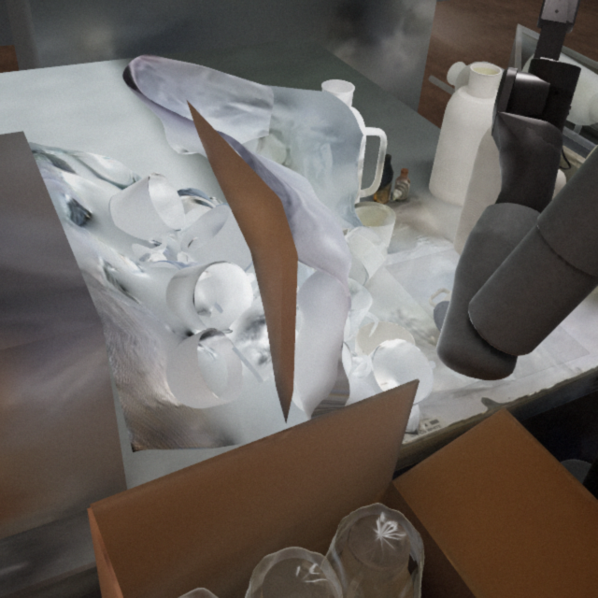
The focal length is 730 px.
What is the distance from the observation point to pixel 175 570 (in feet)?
2.843

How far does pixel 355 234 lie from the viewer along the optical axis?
4.198 feet

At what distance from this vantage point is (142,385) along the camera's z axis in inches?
32.25

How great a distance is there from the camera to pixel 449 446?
1025mm

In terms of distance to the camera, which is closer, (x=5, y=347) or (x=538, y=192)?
(x=5, y=347)

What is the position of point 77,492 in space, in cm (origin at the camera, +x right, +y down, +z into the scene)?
(-27.7, 24.2, 90.6)

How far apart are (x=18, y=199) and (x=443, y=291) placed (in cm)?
70.3

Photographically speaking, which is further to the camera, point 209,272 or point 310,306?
point 209,272

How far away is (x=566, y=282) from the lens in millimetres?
685

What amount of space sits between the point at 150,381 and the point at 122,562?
0.200 meters

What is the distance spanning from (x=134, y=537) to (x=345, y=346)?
32.8 cm

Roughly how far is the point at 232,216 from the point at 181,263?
102 millimetres

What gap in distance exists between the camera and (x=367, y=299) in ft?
3.811

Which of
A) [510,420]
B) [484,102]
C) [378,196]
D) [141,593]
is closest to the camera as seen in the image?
[141,593]

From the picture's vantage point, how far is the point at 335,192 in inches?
50.71

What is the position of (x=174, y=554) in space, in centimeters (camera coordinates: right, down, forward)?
(-14.5, 29.7, 84.3)

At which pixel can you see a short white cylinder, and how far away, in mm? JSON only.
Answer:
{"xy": [231, 285], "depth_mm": 950}

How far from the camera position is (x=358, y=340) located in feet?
3.700
